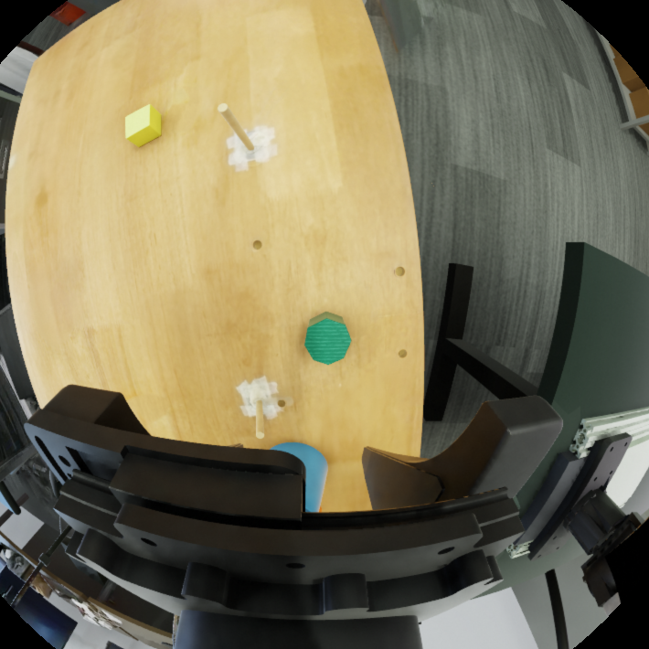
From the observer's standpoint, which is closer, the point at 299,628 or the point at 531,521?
the point at 299,628

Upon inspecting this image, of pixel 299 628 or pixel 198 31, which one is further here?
pixel 198 31

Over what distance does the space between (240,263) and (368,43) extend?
0.287 m

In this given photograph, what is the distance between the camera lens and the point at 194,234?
24.6 centimetres

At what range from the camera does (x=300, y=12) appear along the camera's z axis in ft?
0.608

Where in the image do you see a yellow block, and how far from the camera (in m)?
(148, 119), 0.192 m

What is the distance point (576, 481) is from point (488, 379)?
44.2 cm

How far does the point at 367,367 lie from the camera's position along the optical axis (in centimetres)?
27.5

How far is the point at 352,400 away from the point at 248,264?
0.170 meters

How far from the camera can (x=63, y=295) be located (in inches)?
10.05

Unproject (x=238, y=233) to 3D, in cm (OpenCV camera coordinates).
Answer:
(-8.0, -8.5, 24.7)

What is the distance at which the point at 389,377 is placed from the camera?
0.910 feet

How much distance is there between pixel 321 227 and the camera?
0.246 m

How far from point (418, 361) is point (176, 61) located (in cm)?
44.3

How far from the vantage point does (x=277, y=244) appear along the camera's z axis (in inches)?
9.82

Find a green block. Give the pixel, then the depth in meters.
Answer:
[325,328], 0.229 meters

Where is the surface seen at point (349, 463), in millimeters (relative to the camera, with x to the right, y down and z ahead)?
(30, 161, 301)

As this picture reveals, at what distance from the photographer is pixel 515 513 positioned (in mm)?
32

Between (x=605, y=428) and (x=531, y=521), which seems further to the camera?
(x=531, y=521)

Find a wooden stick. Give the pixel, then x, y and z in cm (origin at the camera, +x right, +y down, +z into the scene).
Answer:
[256,398], at (-6.9, 7.6, 27.5)
